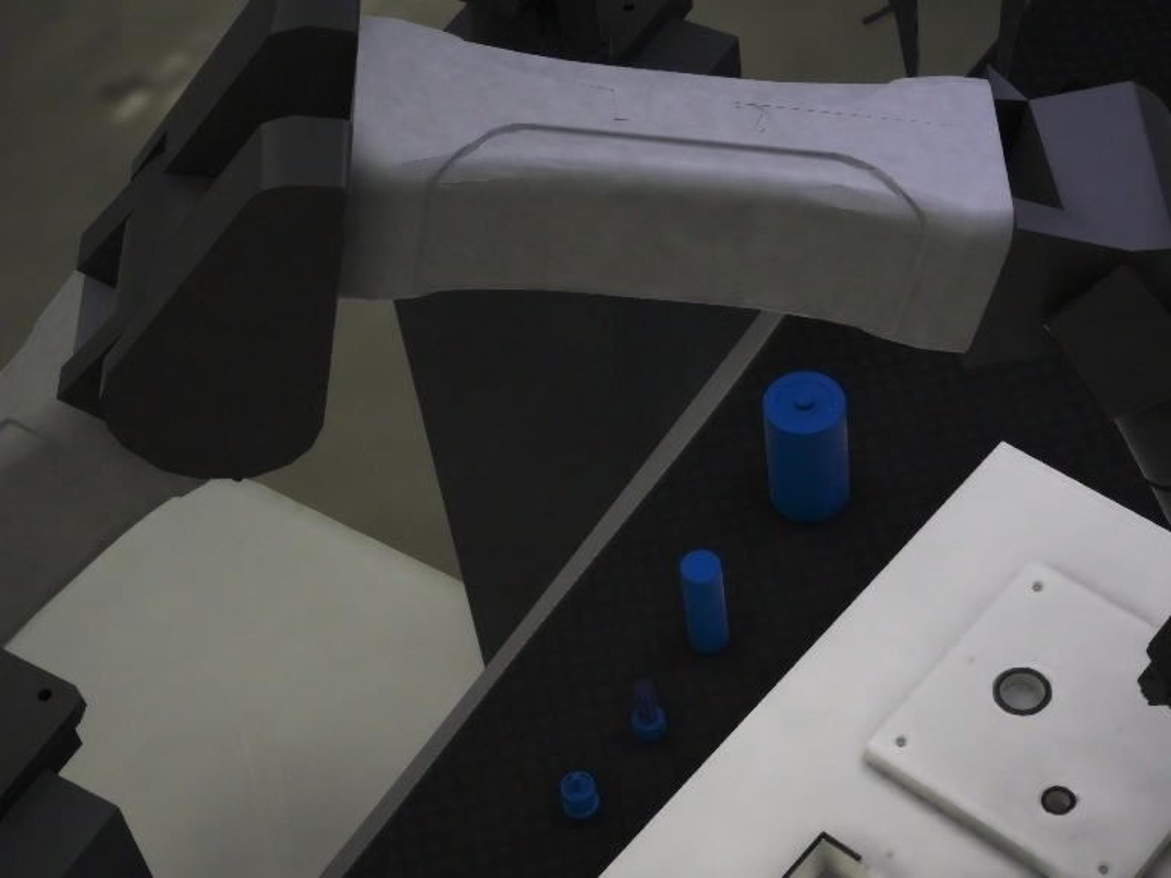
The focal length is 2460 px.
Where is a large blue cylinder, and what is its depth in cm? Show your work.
Position in the image: (821, 430)
Endpoints: (767, 448), (847, 444)
Size in the image = √((847 - 767)² + (448 - 444)²) = 80 px
True size ≈ 3.3 cm
Depth = focal length · true size / size in the image = 2460 · 3.3 / 80 = 101.5 cm
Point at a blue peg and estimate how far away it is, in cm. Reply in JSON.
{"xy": [709, 624], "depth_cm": 97.0}
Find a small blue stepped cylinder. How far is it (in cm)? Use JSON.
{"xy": [580, 796], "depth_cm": 93.4}
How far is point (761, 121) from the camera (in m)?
0.671
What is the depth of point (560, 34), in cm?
115.8
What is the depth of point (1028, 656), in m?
0.951
